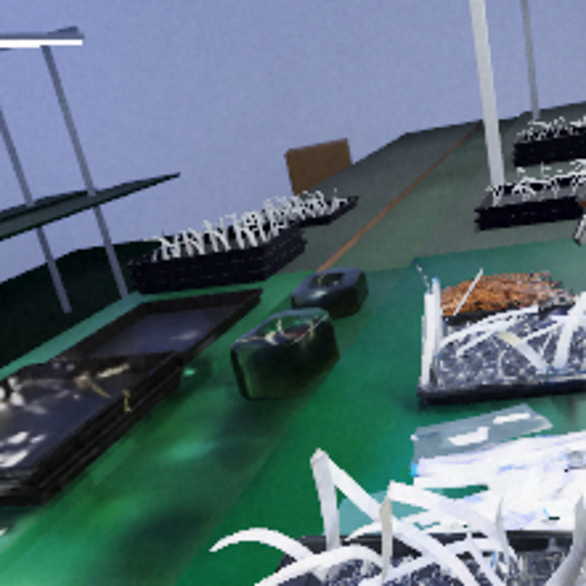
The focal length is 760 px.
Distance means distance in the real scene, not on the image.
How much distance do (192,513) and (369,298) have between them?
887 millimetres

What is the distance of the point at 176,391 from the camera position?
4.477ft

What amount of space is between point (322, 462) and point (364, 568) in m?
0.107

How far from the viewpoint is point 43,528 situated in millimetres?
1004

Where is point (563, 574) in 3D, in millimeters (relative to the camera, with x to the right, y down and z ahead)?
(167, 174, 440)

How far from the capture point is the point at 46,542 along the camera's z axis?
38.62 inches

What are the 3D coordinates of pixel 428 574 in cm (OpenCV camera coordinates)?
(10.6, 22.0, 56.6)

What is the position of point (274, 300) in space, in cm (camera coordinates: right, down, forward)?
(-3.7, 2.8, 182.8)

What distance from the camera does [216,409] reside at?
1.296 meters

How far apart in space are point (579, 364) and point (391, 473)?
1.118ft

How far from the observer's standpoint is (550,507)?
2.391ft

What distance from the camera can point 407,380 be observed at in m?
1.173

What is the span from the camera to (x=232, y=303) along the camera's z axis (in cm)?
186.1

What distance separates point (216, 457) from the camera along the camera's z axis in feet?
3.647

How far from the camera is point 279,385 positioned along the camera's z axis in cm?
126.6
